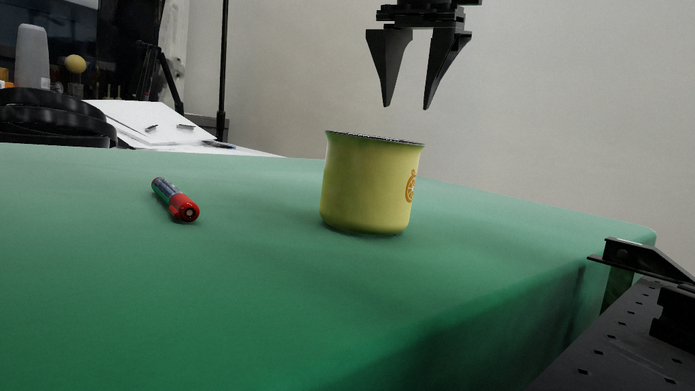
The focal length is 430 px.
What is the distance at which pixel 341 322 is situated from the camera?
0.676ft

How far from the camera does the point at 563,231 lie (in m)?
0.56

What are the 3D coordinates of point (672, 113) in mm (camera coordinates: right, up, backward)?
(971, 245, -1292)

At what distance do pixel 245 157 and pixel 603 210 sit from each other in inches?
45.97

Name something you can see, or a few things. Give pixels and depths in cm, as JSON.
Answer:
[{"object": "red marker cap", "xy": [179, 203], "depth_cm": 34.5}, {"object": "yellow mug", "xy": [372, 195], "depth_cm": 37.2}]

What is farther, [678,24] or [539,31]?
[539,31]

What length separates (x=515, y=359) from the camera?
0.32 meters

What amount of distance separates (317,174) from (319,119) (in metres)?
1.26

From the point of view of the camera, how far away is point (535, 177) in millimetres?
1515

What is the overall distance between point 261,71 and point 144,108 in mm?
1056

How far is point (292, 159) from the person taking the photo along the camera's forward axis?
3.297ft

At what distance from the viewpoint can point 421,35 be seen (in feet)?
5.64

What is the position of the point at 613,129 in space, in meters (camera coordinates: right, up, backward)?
(0.848, 0.209, -1.378)

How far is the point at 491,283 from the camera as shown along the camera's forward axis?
0.978 feet

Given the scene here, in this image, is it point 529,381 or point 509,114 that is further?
point 509,114

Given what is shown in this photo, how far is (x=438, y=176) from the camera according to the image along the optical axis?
1.72 metres

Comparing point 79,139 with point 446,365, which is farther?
point 79,139

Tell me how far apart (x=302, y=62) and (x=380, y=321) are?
1991 mm
